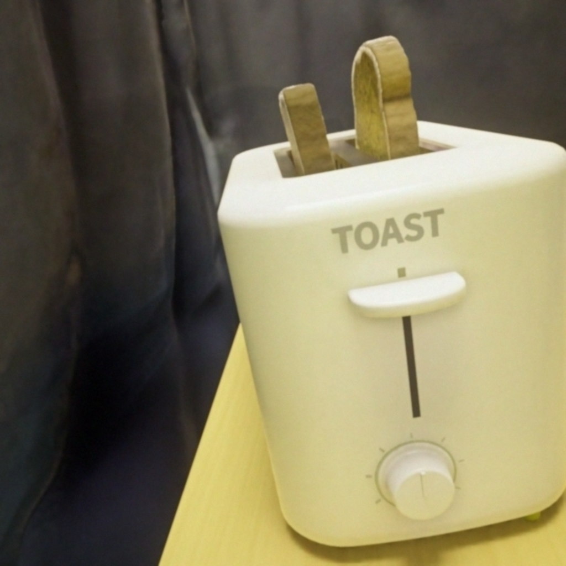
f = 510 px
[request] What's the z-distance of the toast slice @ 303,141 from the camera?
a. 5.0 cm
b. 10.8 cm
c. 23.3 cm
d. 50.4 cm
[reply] c
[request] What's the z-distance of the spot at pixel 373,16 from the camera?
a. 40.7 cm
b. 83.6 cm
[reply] b
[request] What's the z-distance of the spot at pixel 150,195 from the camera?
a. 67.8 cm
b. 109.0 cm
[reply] a
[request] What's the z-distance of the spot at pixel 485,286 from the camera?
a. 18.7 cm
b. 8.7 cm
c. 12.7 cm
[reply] a
